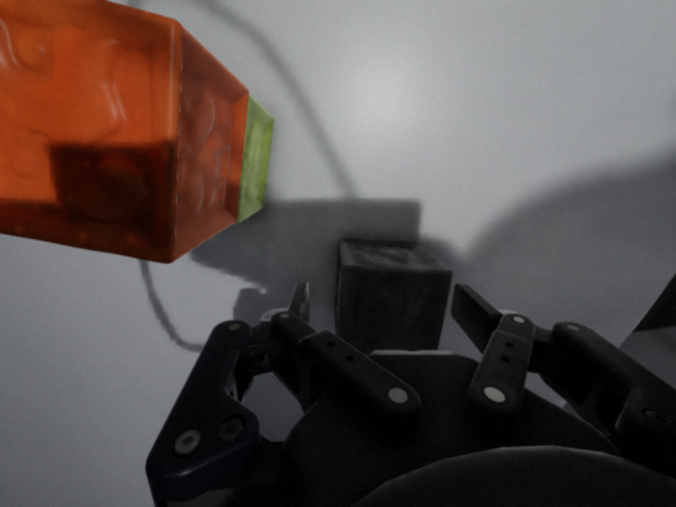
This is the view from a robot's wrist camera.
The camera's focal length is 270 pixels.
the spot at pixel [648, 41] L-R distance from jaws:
right 0.15 metres
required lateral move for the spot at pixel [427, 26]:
right
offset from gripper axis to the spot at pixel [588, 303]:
right 0.16 metres, then down 0.02 metres
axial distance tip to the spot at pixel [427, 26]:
0.02 metres
